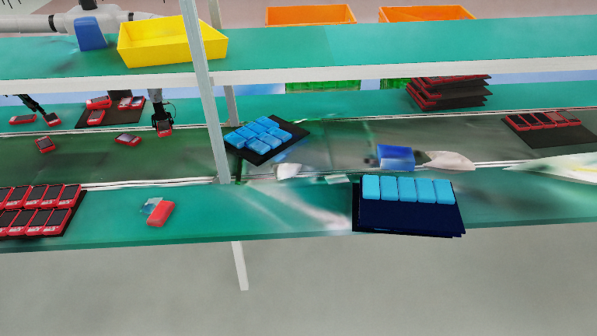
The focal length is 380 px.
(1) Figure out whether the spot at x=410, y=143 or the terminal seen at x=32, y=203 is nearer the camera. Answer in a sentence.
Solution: Between the terminal seen at x=32, y=203 and the spot at x=410, y=143, the one that comes first in depth is the terminal seen at x=32, y=203.
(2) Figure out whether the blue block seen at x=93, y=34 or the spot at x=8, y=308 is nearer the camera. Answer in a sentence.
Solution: Between the spot at x=8, y=308 and the blue block seen at x=93, y=34, the one that comes first in depth is the blue block seen at x=93, y=34.
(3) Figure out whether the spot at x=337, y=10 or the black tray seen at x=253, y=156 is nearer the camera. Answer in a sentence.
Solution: Between the black tray seen at x=253, y=156 and the spot at x=337, y=10, the one that comes first in depth is the black tray seen at x=253, y=156.
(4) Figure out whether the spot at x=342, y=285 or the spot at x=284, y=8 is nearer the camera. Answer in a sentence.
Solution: Between the spot at x=284, y=8 and the spot at x=342, y=285, the one that comes first in depth is the spot at x=342, y=285.
